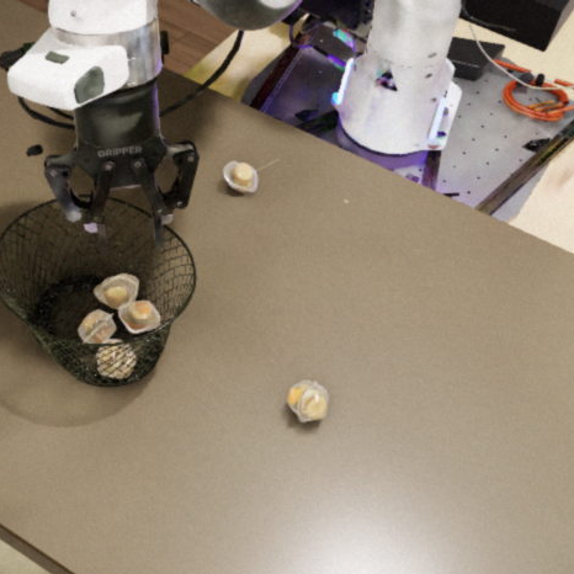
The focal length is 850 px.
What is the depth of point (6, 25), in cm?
123.3
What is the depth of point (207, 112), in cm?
114.9
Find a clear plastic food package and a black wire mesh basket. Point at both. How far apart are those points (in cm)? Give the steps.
Clear plastic food package: pixel (95, 320), depth ≈ 86.5 cm
Black wire mesh basket: pixel (48, 351), depth ≈ 84.5 cm
Gap in the image plane ≈ 5.2 cm
Depth gap = 86.5 − 84.5 = 2.0 cm
Distance = √(gap in the image plane² + depth gap²) = √(5.2² + 2.0²) = 5.6 cm
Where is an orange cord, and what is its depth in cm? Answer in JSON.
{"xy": [506, 95], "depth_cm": 139.3}
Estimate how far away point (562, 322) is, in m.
0.969
